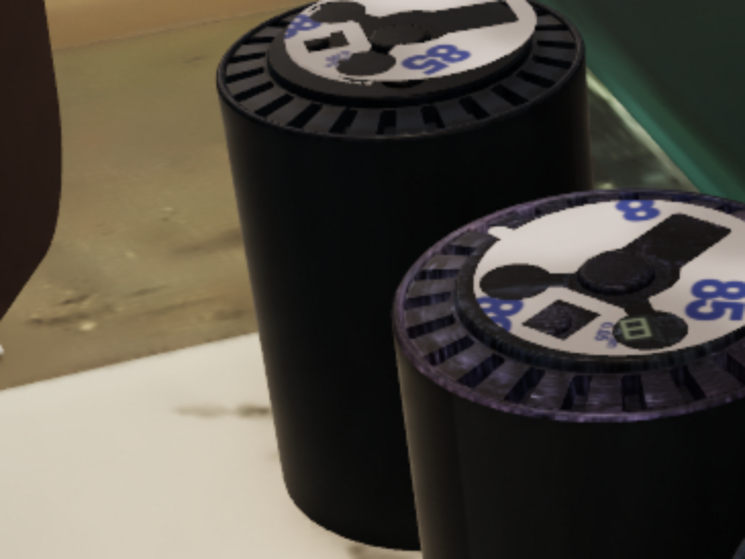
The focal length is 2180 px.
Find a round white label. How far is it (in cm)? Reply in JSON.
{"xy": [486, 45], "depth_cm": 34.9}
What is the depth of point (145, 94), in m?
0.544
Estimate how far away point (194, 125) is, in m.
0.529
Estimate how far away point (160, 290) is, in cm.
46.2
